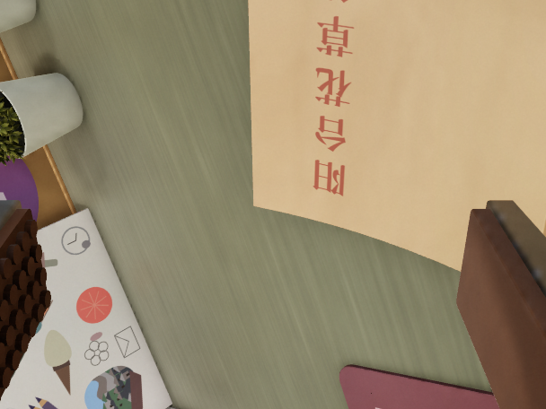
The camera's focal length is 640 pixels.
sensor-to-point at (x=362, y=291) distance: 384 mm
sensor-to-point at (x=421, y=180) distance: 286 mm
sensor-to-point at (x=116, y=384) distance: 590 mm
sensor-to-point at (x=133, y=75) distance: 447 mm
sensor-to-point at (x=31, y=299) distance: 108 mm
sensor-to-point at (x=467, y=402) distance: 359 mm
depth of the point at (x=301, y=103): 302 mm
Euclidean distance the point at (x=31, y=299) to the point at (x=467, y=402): 307 mm
